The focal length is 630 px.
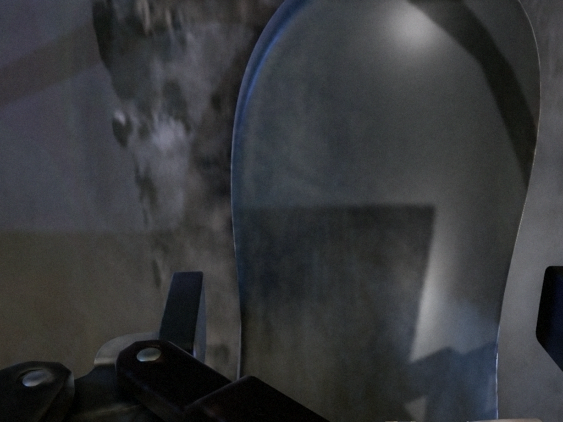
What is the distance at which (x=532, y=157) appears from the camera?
0.14 metres

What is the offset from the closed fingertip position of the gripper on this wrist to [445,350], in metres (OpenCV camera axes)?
(0.017, 0.014, -0.022)

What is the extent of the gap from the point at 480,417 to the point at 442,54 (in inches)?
3.60

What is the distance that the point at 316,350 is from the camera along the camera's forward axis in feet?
0.49

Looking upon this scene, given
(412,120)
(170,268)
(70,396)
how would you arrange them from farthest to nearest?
(170,268)
(412,120)
(70,396)

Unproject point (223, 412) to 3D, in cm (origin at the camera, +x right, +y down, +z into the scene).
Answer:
(-0.8, 2.9, 9.0)

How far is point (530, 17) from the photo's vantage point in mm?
174

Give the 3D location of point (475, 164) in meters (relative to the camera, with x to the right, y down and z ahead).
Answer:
(0.043, -0.010, 0.140)

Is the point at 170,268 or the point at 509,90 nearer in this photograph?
the point at 509,90

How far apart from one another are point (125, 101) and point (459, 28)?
9.1 centimetres

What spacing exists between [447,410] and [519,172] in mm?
61

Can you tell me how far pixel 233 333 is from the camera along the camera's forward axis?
0.654ft

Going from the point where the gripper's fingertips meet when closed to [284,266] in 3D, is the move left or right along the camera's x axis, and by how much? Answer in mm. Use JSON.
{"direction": "left", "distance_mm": 22}

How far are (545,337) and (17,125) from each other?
5.96 inches

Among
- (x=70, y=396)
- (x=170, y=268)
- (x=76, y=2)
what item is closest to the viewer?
(x=70, y=396)

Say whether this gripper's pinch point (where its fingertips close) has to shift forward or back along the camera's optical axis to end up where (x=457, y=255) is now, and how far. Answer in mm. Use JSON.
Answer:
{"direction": "back", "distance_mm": 29}

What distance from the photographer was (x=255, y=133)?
137mm

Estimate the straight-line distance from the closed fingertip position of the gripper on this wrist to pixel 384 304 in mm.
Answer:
28

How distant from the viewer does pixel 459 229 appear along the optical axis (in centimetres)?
14.3

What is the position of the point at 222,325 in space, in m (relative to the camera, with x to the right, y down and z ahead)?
(-0.018, 0.036, 0.198)

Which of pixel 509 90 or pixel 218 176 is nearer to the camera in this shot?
pixel 509 90

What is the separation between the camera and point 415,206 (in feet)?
0.46

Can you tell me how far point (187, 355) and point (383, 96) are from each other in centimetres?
6.7

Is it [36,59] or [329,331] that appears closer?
[329,331]

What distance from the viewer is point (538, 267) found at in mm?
198

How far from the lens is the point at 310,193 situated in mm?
139
